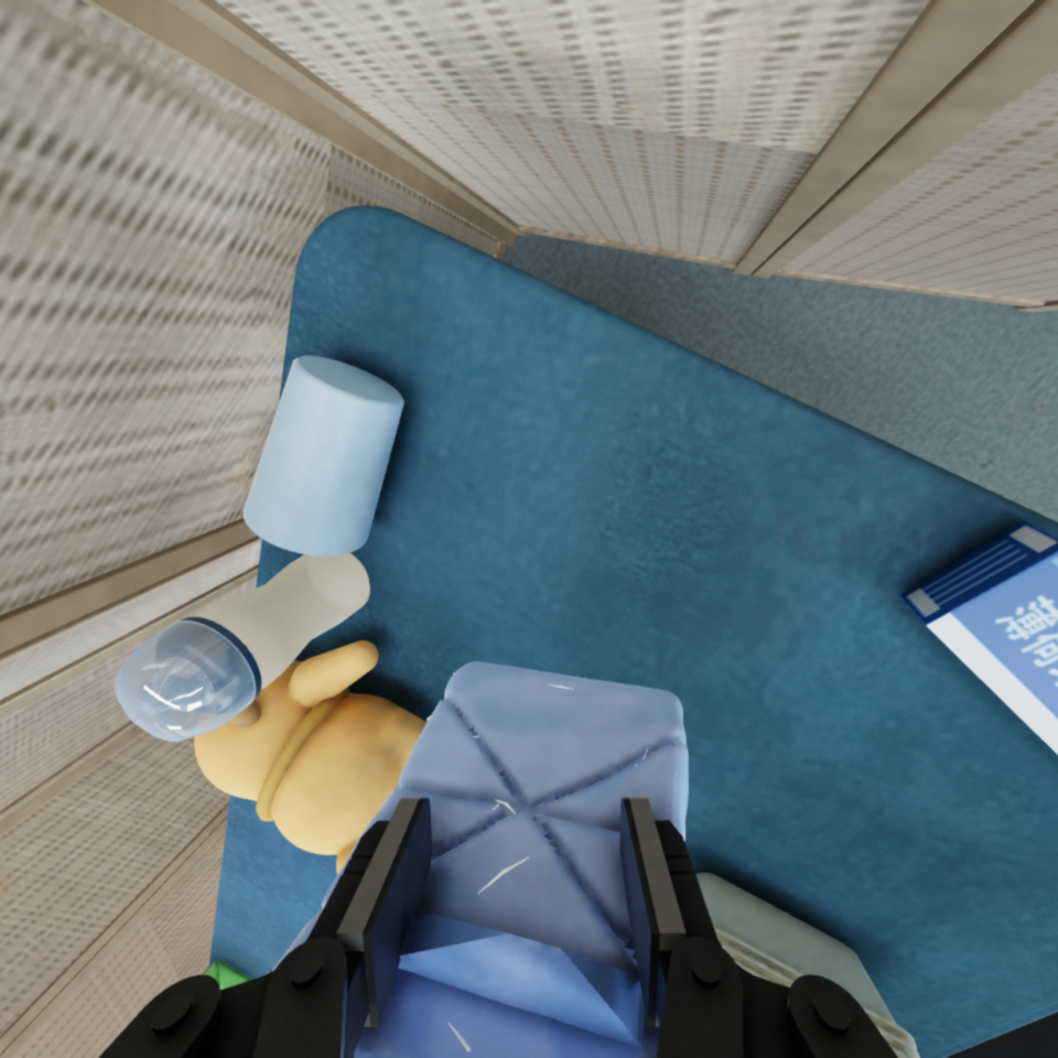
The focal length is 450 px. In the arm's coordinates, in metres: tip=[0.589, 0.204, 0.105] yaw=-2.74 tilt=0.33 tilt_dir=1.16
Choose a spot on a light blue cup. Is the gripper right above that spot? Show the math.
Light blue cup: pixel (319, 441)
Going straight down, the gripper lands at: (613, 552)
Gap right in the image ≈ -0.150 m
Gap up in the image ≈ 0.074 m
Image right, in the arm's axes = (cos(yaw), sin(yaw)) = (cos(-2.74), sin(-2.74)) = (-0.920, -0.391)
Image up, in the arm's axes = (-sin(yaw), cos(yaw)) = (0.391, -0.920)
Move = gap right × image right + gap up × image up = -0.150 × (-0.920, -0.391) + 0.074 × (0.391, -0.920) = (0.167, -0.009) m
New position = tip + move = (0.589, 0.204) + (0.167, -0.009) = (0.756, 0.195) m
Length of the move = √(0.167² + (-0.009)²) = 0.167 m
Lined up (within 0.02 m)? 0.167 ≥ 0.02, so no
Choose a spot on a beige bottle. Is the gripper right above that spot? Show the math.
Beige bottle: pixel (246, 648)
Going straight down, the gripper lands at: (613, 552)
Gap right in the image ≈ -0.181 m
Gap up in the image ≈ -0.029 m
Image right, in the arm's axes = (cos(yaw), sin(yaw)) = (cos(-2.74), sin(-2.74)) = (-0.920, -0.391)
Image up, in the arm's axes = (-sin(yaw), cos(yaw)) = (0.391, -0.920)
Move = gap right × image right + gap up × image up = -0.181 × (-0.920, -0.391) + (-0.029) × (0.391, -0.920) = (0.155, 0.097) m
New position = tip + move = (0.589, 0.204) + (0.155, 0.097) = (0.744, 0.301) m
Length of the move = √(0.155² + 0.097²) = 0.183 m
Lined up (within 0.02 m)? 0.183 ≥ 0.02, so no
